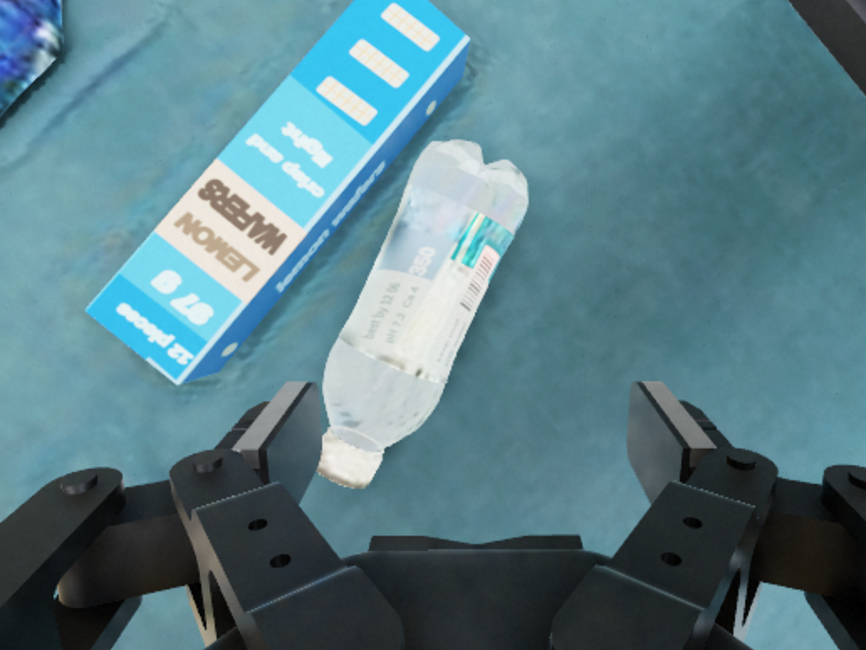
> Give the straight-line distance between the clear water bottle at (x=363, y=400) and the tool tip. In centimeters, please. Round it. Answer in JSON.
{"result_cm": 12}
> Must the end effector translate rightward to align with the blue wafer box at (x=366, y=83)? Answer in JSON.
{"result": false}
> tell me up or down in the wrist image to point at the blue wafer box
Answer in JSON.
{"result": "up"}
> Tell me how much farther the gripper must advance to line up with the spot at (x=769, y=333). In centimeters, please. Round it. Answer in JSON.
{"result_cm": 18}
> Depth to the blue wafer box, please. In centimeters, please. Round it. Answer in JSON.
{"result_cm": 27}
